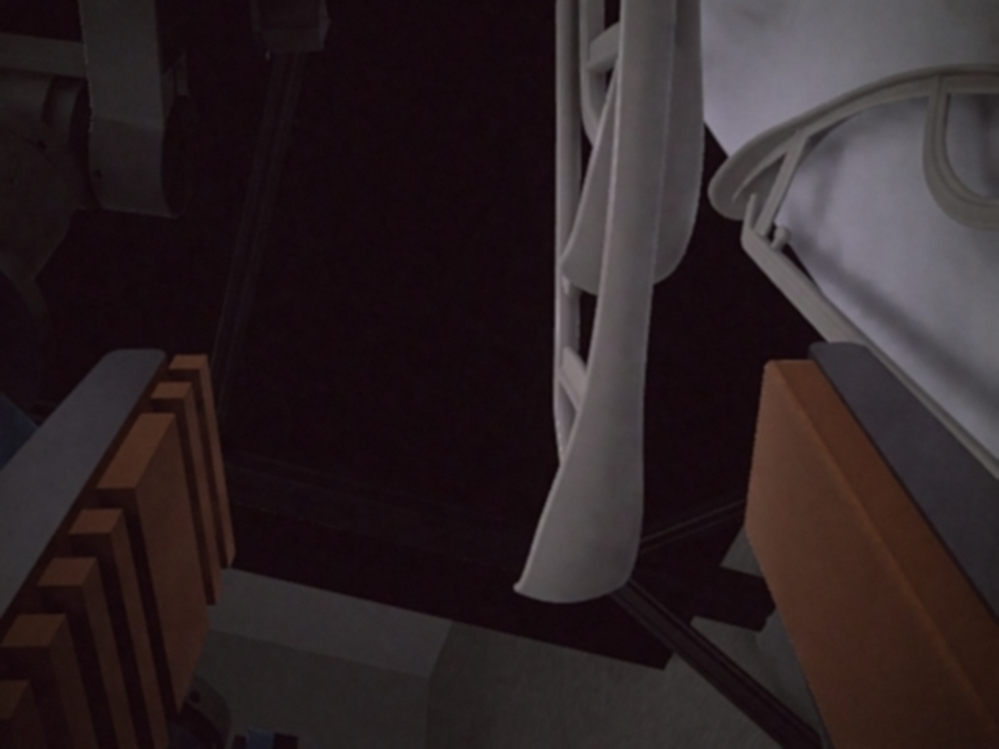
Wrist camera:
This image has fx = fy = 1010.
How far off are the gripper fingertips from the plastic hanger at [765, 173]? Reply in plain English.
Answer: From the fingertips, the distance to the plastic hanger at [765, 173] comes to 0.448 metres.
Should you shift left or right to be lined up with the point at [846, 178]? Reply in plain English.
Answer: Horizontally, the point at [846, 178] is offset from the gripper to the right.
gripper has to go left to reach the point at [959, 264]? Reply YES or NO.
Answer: NO
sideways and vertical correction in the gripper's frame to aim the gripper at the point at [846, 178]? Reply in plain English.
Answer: Aligning the claw with the point at [846, 178] in the tool frame takes 0.155 metres to the right and 0.080 metres down.
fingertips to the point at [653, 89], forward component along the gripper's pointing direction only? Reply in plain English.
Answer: The fingertips would draw even with the point at [653, 89] after a forward move of 0.154 metres.
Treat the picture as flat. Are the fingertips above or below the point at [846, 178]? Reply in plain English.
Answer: The fingertips appear below the point at [846, 178] in the picture.
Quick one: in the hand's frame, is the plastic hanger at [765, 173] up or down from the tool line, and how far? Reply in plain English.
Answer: The up/down move of the end effector in its own frame that lines it up with the plastic hanger at [765, 173] is 0.095 metres down.
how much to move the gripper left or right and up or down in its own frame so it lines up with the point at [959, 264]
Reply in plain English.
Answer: The in-plane displacement from the gripper axis to the point at [959, 264] amounts to 0.156 metres to the right and 0.078 metres down.
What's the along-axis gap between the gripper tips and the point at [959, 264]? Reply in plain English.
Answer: The along-axis distance from the fingertips to the point at [959, 264] works out to 0.244 metres.
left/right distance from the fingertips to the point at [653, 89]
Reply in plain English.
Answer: Centering the tool tip on the point at [653, 89] calls for a sideways translation of 0.037 metres to the right.
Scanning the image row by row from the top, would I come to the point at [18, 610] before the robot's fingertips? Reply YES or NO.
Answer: NO.
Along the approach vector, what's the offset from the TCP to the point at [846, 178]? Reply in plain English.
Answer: The fingertips would draw even with the point at [846, 178] after a forward move of 0.351 metres.
